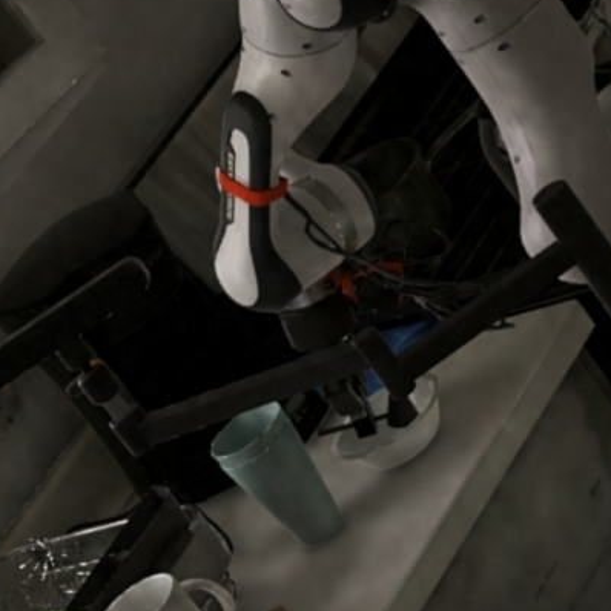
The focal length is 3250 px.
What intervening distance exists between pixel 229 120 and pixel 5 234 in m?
0.766

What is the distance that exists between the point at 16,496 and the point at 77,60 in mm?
598

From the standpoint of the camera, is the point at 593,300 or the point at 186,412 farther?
the point at 593,300

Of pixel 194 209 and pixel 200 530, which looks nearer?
pixel 200 530

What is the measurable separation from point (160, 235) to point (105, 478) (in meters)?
0.375

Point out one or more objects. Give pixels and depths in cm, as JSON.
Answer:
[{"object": "light blue cup", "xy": [284, 487], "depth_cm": 341.8}]

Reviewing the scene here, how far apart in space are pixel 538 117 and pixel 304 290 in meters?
0.481

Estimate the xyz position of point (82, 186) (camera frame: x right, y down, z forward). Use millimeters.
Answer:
(-274, -146, 3986)

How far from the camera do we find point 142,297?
364.2 cm

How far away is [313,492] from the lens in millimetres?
3436

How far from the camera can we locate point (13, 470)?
381.9cm

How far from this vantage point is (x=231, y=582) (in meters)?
3.483

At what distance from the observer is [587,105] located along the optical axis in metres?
2.998

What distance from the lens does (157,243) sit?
143.58 inches

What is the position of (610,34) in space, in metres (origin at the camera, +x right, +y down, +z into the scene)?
(0.361, -0.321, 3.863)

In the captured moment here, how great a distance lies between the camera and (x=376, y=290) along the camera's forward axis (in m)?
3.377

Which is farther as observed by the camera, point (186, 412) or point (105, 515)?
point (105, 515)

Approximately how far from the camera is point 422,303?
333.0cm
